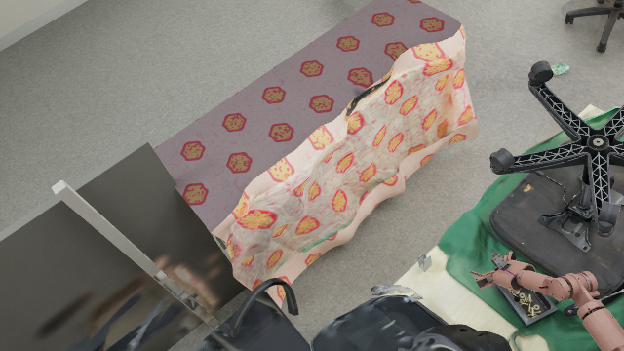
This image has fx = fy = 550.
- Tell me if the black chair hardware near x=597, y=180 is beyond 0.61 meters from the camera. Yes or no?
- yes
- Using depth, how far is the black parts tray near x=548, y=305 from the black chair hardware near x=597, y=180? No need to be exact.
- The distance is about 0.5 meters.
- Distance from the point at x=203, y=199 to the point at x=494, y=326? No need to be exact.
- approx 1.1 meters
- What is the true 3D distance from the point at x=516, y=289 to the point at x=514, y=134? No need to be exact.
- It comes to 1.9 meters.
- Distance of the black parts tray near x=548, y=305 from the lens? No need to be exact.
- Close to 1.7 meters.
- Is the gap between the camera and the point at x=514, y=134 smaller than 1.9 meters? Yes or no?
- no
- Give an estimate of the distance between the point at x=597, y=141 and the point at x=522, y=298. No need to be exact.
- About 0.6 meters.
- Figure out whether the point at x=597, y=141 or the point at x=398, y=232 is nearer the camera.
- The point at x=597, y=141 is in front.
